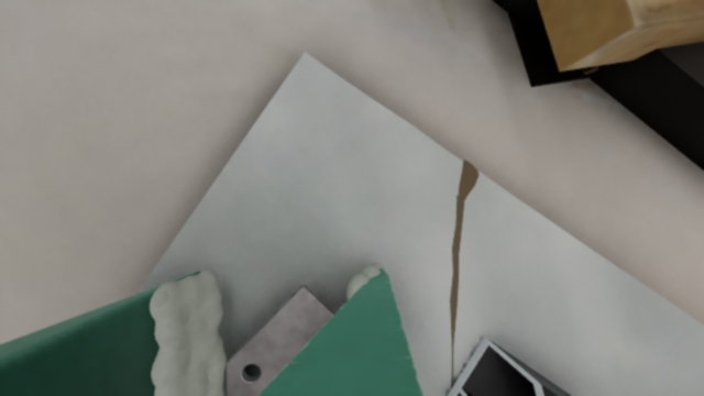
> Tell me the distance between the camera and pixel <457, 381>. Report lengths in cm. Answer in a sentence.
Looking through the camera, pixel <457, 381> is about 6.4 cm away.
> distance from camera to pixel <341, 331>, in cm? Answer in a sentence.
By my estimate, pixel <341, 331> is 3.3 cm from the camera.
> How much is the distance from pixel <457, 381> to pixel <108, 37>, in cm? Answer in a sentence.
In the real scene, pixel <457, 381> and pixel <108, 37> are separated by 15.4 cm, point to point.
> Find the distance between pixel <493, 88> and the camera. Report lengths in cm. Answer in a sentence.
Looking through the camera, pixel <493, 88> is about 8.2 cm away.
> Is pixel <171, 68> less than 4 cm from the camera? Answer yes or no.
no
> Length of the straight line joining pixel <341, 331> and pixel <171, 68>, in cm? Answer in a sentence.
The Euclidean distance from pixel <341, 331> to pixel <171, 68> measures 9.9 cm.
